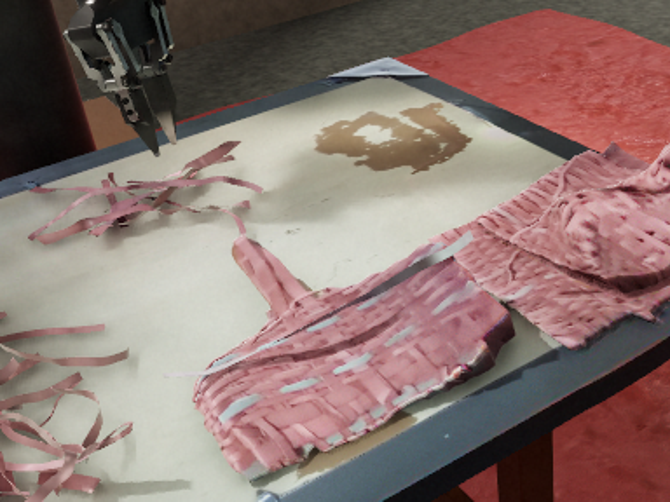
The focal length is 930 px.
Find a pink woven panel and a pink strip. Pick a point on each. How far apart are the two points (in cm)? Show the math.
Pink woven panel: at (344, 396), depth ≈ 59.8 cm
Pink strip: at (84, 225), depth ≈ 81.9 cm
Gap across the image ≈ 27.8 cm
Depth gap = 81.9 - 59.8 = 22.1 cm
Distance = √(gap across the image² + depth gap²) = √(27.8² + 22.1²) = 35.5 cm
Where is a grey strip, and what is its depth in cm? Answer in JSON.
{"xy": [461, 243], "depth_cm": 65.9}
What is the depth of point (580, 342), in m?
0.64
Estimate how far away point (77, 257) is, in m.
0.79
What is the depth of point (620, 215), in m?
0.71
